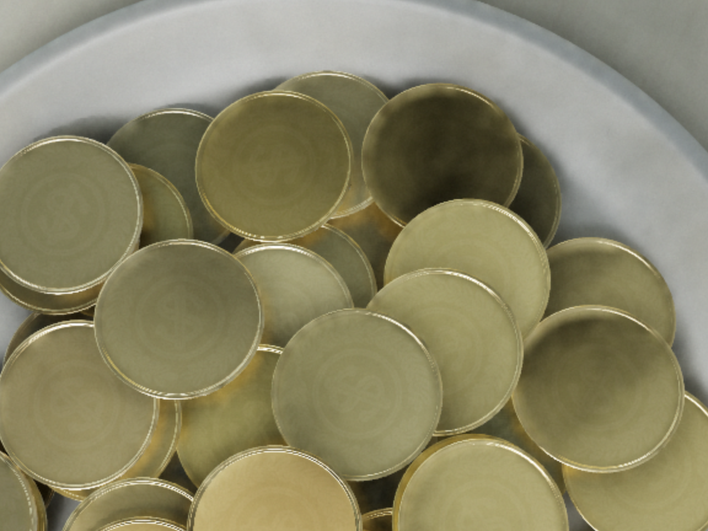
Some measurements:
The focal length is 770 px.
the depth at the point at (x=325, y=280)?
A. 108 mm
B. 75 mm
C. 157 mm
C
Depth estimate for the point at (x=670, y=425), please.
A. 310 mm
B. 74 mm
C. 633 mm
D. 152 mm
D
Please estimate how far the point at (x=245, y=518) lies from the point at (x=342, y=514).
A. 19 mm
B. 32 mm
A
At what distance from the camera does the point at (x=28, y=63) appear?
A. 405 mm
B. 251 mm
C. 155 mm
C
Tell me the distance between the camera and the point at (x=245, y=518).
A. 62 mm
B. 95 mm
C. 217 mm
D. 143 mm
D
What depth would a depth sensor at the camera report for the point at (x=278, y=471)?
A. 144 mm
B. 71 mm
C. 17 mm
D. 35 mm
A
